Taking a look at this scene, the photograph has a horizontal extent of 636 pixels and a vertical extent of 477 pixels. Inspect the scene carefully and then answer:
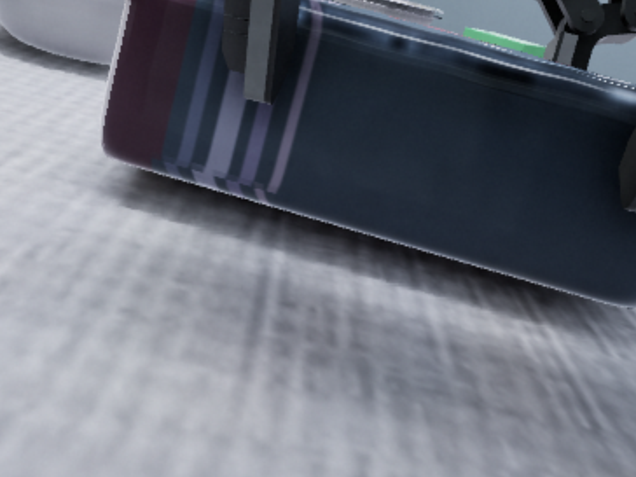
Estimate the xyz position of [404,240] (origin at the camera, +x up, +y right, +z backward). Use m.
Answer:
(0.000, 0.023, -0.213)

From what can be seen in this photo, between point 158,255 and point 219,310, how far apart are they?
1.06 inches

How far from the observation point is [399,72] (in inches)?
7.79

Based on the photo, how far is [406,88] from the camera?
7.83 inches

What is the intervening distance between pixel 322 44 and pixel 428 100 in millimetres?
30

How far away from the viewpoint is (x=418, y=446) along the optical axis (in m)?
0.143

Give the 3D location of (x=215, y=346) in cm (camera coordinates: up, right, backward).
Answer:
(-2.1, -2.0, -15.7)

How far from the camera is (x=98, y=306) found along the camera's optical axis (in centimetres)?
15.9

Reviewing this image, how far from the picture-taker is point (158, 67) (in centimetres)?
20.4

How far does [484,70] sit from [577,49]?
0.117 meters

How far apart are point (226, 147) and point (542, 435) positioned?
10.3 centimetres

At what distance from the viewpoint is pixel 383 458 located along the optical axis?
137 mm

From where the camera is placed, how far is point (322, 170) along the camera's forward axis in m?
0.206

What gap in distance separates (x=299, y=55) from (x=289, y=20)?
0.018 metres

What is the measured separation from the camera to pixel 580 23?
0.954 feet

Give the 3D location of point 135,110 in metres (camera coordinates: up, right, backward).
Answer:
(0.034, -0.048, -0.207)

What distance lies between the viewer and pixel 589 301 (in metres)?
0.240
